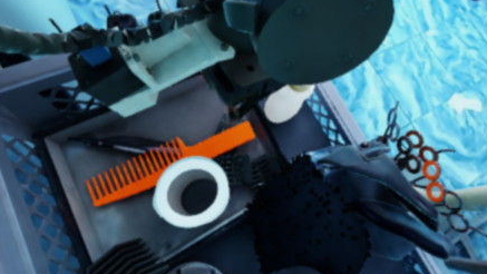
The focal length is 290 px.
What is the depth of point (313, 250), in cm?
23.9
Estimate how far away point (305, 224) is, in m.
0.239
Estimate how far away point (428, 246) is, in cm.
24.2
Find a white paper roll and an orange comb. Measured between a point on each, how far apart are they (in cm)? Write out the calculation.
White paper roll: at (175, 184), depth ≈ 30.4 cm
Orange comb: at (115, 195), depth ≈ 33.6 cm
Difference in the image plane ≈ 8.4 cm
Depth difference = 33.6 − 30.4 = 3.2 cm
Total distance = √(difference in the image plane² + depth difference²) = √(8.4² + 3.2²) = 9.0 cm
